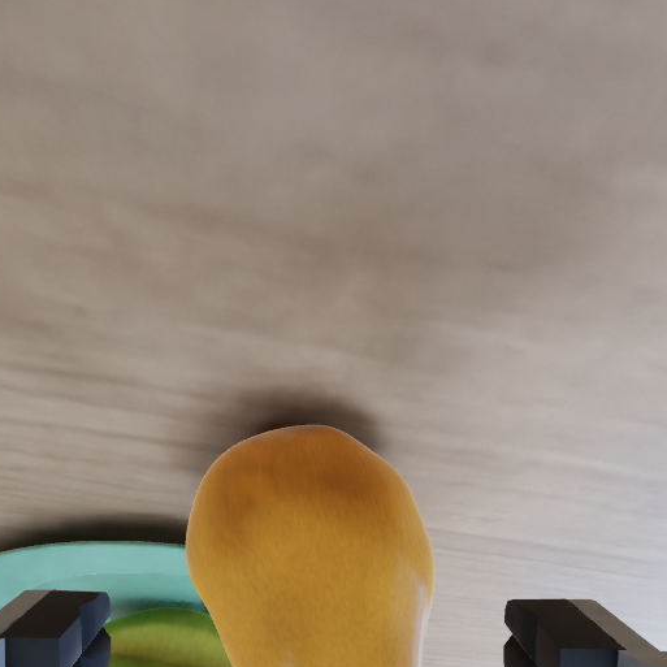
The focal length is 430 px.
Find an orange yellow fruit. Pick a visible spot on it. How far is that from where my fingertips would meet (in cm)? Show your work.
Where the fingertips would meet: pixel (305, 628), depth ≈ 8.4 cm
Orange yellow fruit: pixel (310, 516), depth ≈ 9.9 cm
Forward = object depth - fingertip depth = 9.9 - 8.4 = 1.5 cm
Right of the fingertips ≈ 0.1 cm
Down from the fingertips ≈ -1.7 cm
Distance = √(forward² + right² + down²) = √(1.5² + 0.1² + (-1.7)²) = 2.3 cm
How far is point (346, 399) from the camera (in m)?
0.133
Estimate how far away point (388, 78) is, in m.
0.076
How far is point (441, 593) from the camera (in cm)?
24.0
